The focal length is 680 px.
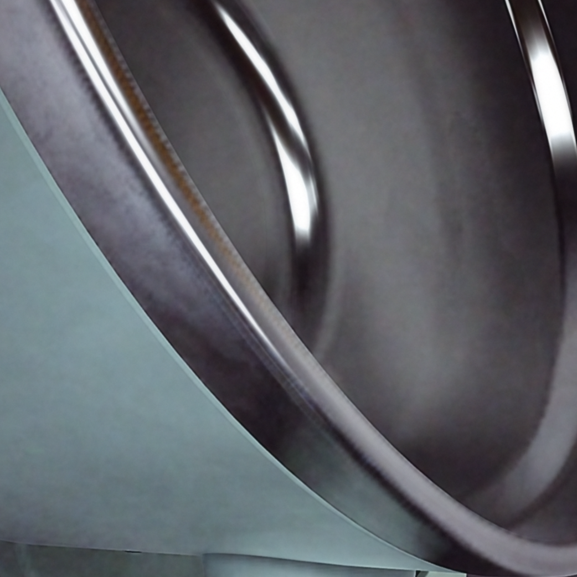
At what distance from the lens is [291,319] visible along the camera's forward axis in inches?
7.25

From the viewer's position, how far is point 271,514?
5.7 centimetres

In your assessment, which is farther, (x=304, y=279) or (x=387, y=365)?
(x=304, y=279)

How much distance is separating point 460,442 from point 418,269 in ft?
0.20

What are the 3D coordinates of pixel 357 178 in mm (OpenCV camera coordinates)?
(19, -31, 192)

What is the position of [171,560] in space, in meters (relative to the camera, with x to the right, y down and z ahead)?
(-0.038, 0.088, 0.219)

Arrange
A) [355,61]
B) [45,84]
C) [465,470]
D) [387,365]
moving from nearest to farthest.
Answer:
[45,84]
[465,470]
[387,365]
[355,61]

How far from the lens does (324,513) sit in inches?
2.09

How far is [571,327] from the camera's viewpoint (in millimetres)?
136

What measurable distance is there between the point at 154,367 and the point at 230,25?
6.47 inches

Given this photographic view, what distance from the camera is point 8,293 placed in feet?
0.16

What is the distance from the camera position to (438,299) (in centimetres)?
16.3

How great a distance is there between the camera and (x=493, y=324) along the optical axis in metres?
0.15

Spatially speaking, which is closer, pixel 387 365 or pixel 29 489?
pixel 29 489

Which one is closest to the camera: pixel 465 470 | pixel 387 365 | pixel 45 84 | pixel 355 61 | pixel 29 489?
pixel 45 84

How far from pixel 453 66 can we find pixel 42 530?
141 millimetres

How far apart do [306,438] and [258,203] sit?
0.15 meters

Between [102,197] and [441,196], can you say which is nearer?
[102,197]

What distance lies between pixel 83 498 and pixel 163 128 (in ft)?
0.38

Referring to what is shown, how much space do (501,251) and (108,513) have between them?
0.12 metres

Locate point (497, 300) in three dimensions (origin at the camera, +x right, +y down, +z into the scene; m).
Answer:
(0.047, 0.003, 0.152)

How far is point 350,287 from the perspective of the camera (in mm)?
185

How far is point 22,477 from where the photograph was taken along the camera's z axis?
0.07 metres
